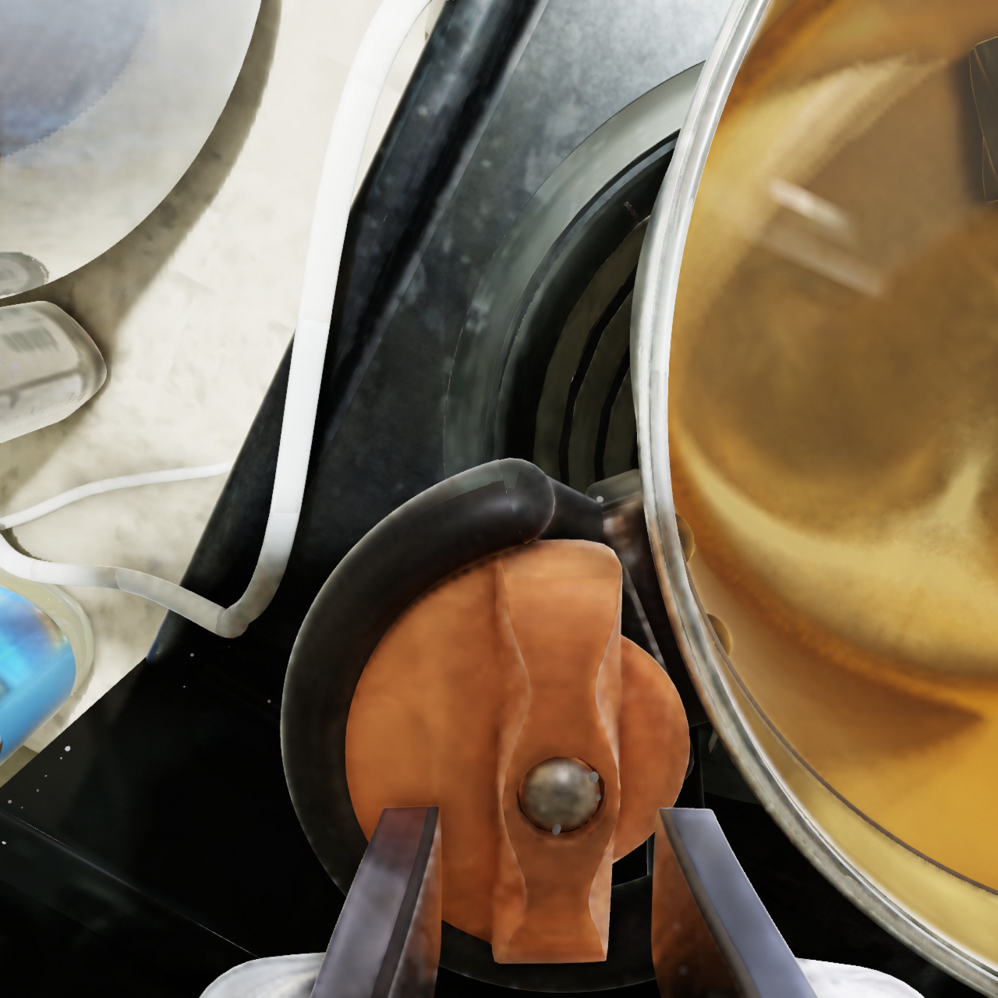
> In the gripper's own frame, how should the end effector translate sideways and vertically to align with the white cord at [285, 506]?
Left 6.7 centimeters, up 2.0 centimeters.
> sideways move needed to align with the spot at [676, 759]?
Right 2.0 centimeters.
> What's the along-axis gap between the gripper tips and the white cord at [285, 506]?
Approximately 15.0 centimeters.
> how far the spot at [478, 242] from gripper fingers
Approximately 20.5 centimeters.
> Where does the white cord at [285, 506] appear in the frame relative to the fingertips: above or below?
Above.
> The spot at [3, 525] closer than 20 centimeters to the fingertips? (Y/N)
N.
